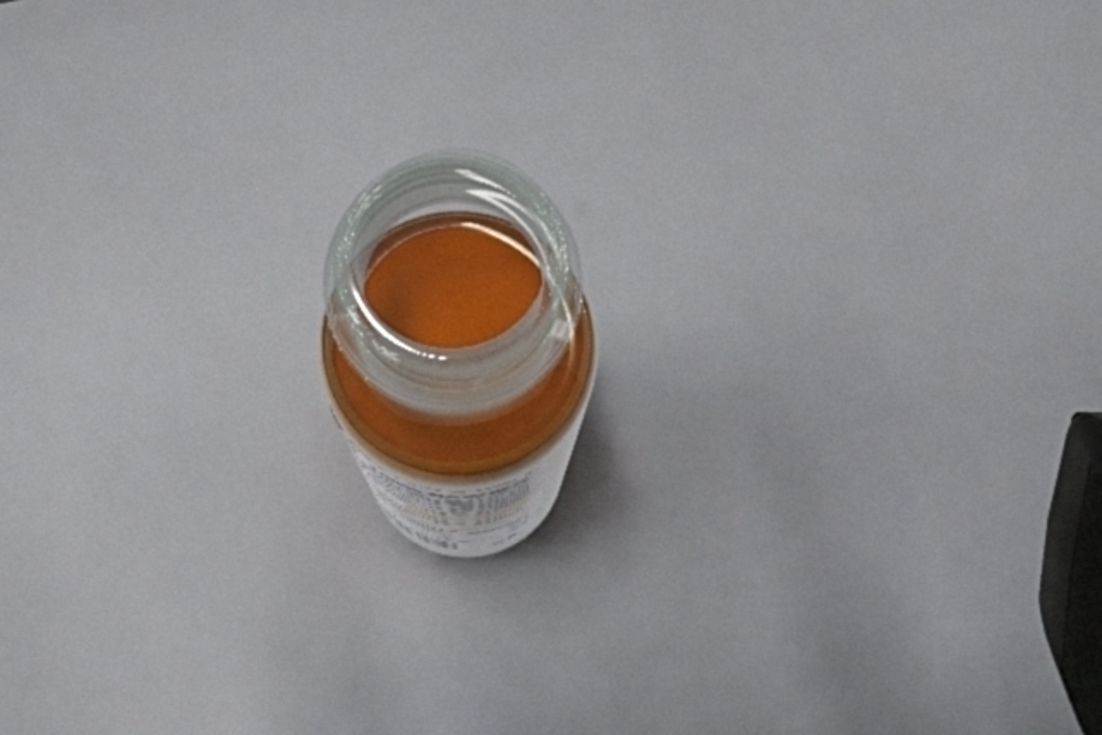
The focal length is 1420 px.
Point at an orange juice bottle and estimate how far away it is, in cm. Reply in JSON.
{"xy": [486, 402], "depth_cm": 22.0}
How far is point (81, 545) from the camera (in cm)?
38.5
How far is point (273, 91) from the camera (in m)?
0.426
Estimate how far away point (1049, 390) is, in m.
0.391
